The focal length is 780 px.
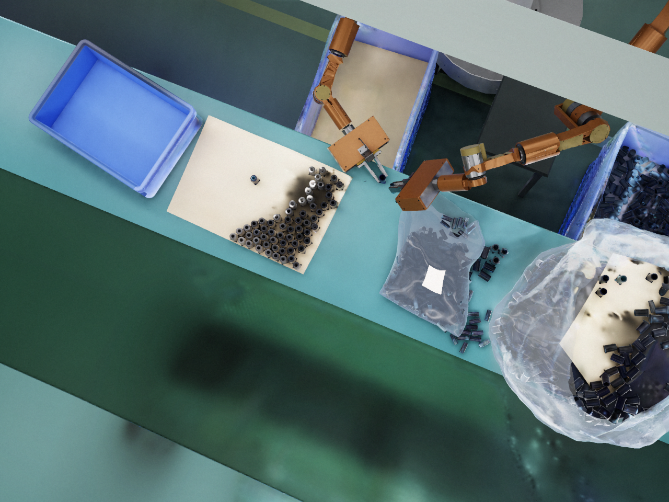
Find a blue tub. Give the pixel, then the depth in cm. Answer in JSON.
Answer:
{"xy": [144, 121], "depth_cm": 231.0}

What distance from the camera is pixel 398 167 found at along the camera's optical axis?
2480 millimetres

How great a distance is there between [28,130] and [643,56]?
72.60 inches

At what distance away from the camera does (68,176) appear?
231.6cm

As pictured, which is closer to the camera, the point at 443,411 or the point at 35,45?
the point at 443,411

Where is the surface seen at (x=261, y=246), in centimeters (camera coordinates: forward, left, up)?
(222.1, 20.6, 1.4)

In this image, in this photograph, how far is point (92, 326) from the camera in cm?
226.4

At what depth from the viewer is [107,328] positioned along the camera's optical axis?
7.416ft

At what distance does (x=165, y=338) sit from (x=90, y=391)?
0.261 meters

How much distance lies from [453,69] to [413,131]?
300 mm

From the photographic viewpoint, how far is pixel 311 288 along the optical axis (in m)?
2.226

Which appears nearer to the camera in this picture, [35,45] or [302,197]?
[302,197]

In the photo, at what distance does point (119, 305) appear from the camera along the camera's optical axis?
2.266m

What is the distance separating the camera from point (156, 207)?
2286mm

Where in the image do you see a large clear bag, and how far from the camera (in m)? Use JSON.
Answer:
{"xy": [543, 340], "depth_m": 2.046}

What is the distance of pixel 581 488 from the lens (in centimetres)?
211.7

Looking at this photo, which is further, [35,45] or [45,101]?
[35,45]

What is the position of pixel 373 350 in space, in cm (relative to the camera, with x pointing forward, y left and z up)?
(220.1, -10.9, -27.9)

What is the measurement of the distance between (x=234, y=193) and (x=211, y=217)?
0.319 feet
